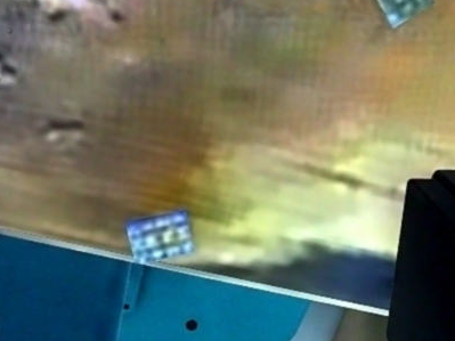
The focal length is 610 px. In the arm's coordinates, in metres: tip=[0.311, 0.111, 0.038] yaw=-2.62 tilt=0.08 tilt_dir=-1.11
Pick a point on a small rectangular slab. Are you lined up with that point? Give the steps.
Small rectangular slab: pixel (165, 237)
Going straight down, the gripper lands at: (192, 190)
Gap right in the image ≈ -0.004 m
Gap up in the image ≈ -0.008 m
Image right, in the arm's axes = (cos(yaw), sin(yaw)) = (cos(-2.62), sin(-2.62)) = (-0.867, -0.498)
Image up, in the arm's axes = (-sin(yaw), cos(yaw)) = (0.498, -0.867)
Move = gap right × image right + gap up × image up = -0.004 × (-0.867, -0.498) + (-0.008) × (0.498, -0.867) = (-0.001, 0.009) m
Goal = tip + move = (0.311, 0.111) + (-0.001, 0.009) = (0.310, 0.120) m
Length of the move = √((-0.001)² + 0.009²) = 0.009 m
Lined up (within 0.02 m)? 0.009 < 0.02, so yes
